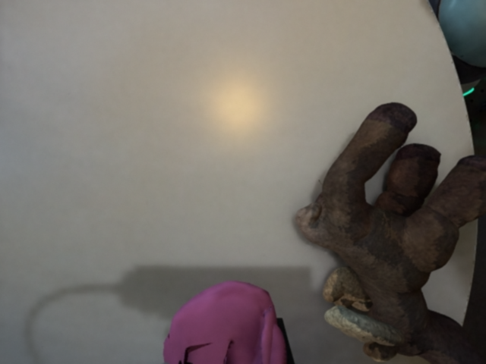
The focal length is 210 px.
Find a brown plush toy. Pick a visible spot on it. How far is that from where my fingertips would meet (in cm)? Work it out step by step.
Where the fingertips would meet: pixel (238, 330), depth ≈ 13.0 cm
Brown plush toy: pixel (408, 247), depth ≈ 15.5 cm
Ahead = object depth - fingertip depth = 15.5 - 13.0 = 2.5 cm
Right of the fingertips ≈ 12.2 cm
Down from the fingertips ≈ -4.3 cm
Total distance = √(ahead² + right² + down²) = √(2.5² + 12.2² + (-4.3)²) = 13.2 cm
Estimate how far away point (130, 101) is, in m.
0.20
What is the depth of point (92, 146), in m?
0.20
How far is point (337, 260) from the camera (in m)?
0.21
